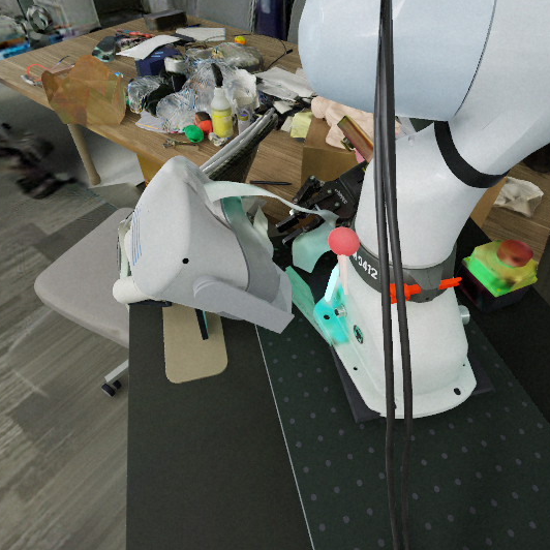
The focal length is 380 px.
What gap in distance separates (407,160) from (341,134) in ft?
1.899

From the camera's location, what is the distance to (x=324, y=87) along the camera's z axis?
0.288m

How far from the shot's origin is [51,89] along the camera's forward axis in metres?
1.388

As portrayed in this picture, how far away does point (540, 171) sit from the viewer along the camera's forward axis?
124.7cm

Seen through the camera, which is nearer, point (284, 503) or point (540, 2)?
point (540, 2)

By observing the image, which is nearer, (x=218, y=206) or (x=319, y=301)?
(x=218, y=206)

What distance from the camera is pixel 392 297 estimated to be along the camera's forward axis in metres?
0.383

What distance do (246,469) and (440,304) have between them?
28.0cm

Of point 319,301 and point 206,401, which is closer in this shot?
point 206,401

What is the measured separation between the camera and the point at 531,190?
1175 mm

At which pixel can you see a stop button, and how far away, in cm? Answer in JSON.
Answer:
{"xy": [505, 274], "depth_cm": 53.3}

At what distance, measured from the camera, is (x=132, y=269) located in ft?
1.279

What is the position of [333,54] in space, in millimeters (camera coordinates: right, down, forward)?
(41, -157, 261)

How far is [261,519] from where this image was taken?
41.5 centimetres

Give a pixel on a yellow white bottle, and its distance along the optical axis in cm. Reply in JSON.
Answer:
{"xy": [222, 107], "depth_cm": 128.4}

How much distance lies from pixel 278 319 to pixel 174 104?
1.180 m

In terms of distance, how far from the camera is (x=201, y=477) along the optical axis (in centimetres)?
43.9

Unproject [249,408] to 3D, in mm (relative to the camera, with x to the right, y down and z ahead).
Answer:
(-31, 162, 486)

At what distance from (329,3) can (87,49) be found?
2.212m

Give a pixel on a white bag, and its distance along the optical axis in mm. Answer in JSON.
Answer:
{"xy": [240, 84], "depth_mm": 1475}

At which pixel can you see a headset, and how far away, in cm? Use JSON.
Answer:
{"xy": [180, 219], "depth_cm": 35.7}
